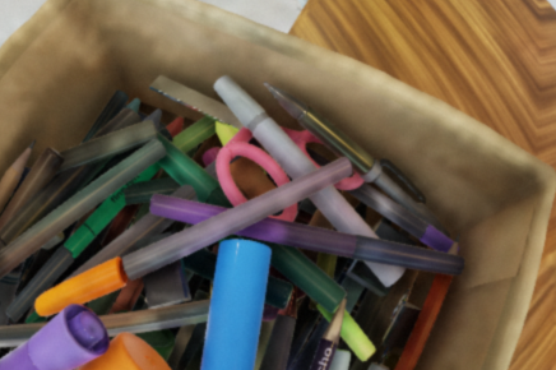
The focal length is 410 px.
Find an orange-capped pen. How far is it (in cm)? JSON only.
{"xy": [239, 214], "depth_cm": 13.6}
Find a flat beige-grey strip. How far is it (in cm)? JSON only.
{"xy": [177, 92], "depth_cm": 18.9}
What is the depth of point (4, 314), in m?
0.16
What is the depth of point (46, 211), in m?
0.15
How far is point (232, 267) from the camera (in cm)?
13.1
